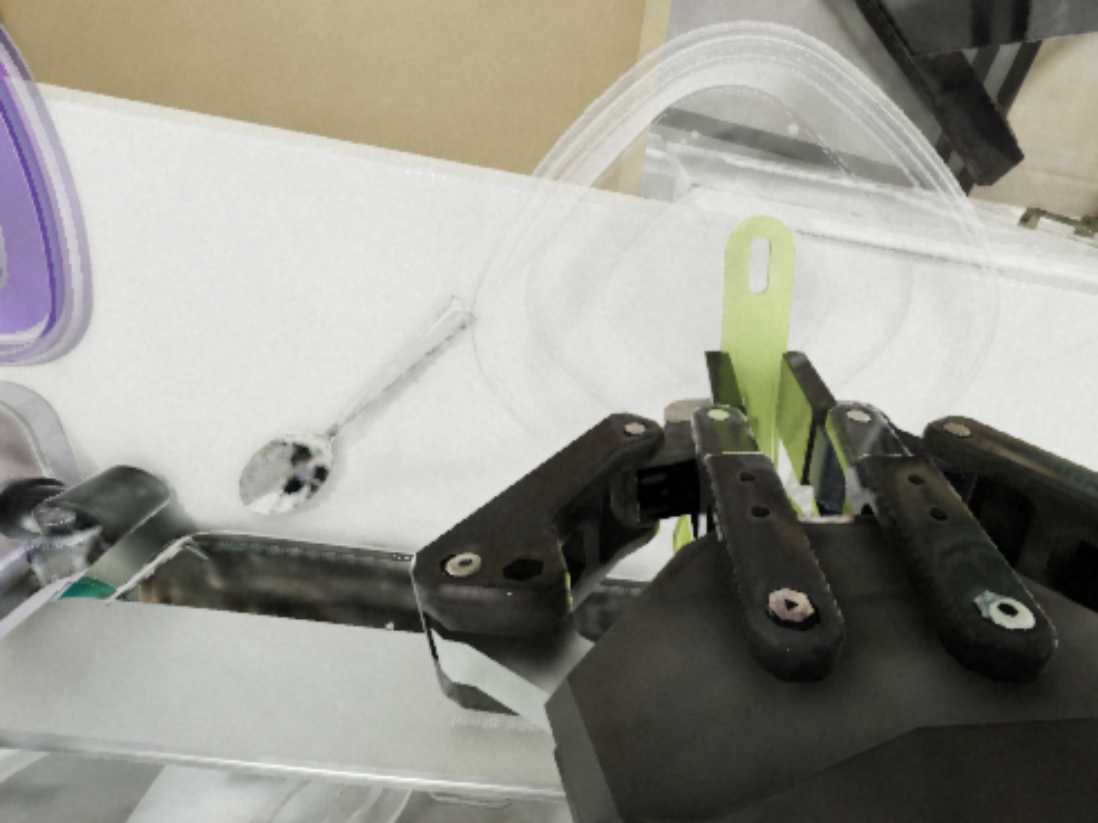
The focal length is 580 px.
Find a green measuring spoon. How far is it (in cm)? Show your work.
Pixel: (750, 336)
Opposite edges: (720, 338), (786, 343)
Size in pixels = sqrt((786 - 720)^2 + (343 - 338)^2) = 66 px
True size ≈ 1.8 cm
Depth = focal length * true size / size in pixels = 580 * 1.8 / 66 = 15.8 cm
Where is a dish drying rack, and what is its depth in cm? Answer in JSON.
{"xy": [21, 696], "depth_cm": 21.6}
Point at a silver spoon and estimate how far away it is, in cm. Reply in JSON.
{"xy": [269, 490], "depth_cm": 30.4}
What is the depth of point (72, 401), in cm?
28.8
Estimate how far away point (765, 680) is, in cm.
6.9
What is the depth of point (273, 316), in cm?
26.3
